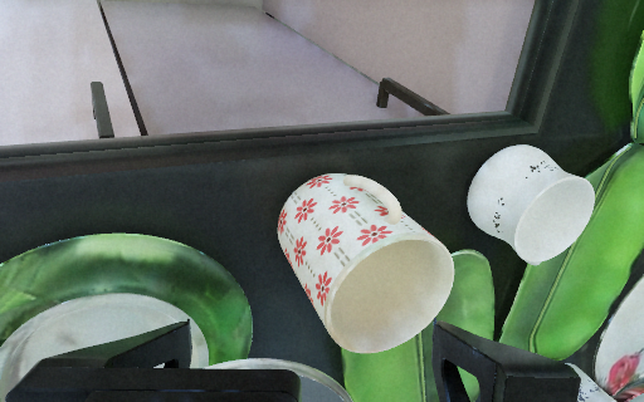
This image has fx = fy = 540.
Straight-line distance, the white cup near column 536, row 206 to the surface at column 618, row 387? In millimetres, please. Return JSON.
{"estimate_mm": 394}

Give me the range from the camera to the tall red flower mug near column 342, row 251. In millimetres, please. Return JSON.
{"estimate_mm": 287}

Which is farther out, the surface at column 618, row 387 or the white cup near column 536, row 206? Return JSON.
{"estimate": "surface at column 618, row 387"}

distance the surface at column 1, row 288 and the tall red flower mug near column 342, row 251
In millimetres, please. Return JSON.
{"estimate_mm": 191}

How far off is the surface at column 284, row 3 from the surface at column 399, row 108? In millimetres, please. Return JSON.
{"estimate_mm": 449}

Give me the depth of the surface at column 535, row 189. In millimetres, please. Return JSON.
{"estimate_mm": 364}

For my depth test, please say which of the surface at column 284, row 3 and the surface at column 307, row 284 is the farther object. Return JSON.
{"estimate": "surface at column 284, row 3"}

